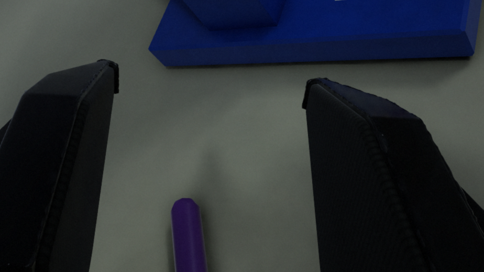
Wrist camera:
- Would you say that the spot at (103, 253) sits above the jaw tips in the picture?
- Nope.
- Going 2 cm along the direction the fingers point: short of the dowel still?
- Yep.
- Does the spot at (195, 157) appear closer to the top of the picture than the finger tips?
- Nope.
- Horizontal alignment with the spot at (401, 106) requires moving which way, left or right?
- Right.
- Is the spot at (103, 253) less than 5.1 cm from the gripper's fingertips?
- Nope.
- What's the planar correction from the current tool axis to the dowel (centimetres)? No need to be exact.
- 1 cm left, 7 cm down.
